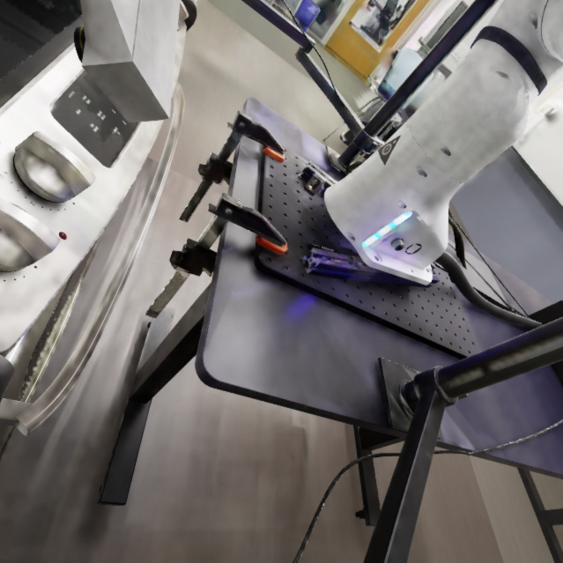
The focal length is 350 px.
**Question:** Work out how far the stove knob at pixel (42, 175) is from point (104, 383). Give it in centimetres. No need to be exact. Don't use digits.
**Answer:** ninety-seven centimetres

**Question:** How far off is point (3, 328) from whoever took this picture (centimetres)? No need to be exact. Don't use digits.
**Answer:** twenty-four centimetres

**Question:** At what distance from the camera does the stove knob at pixel (42, 175) appear (centimetres)? No need to be exact. Don't use digits.
**Answer:** twenty-eight centimetres

**Question:** camera to point (129, 87) distance pls
Give it in centimetres. No need to be exact. Don't use digits.
**Answer:** fifteen centimetres

**Question:** Looking at this photo, what's the depth of point (56, 493) (centimetres)? No need to be exact. Don't use digits.
**Answer:** eighty-eight centimetres

**Question:** Looking at this photo, what's the depth of point (115, 290) (centimetres)? No need to be exact. Don't use digits.
**Answer:** forty-three centimetres

**Question:** What's the distance from my viewpoint to point (507, 326) (centimetres)? No need to be exact. Don't use digits.
**Answer:** eighty-one centimetres

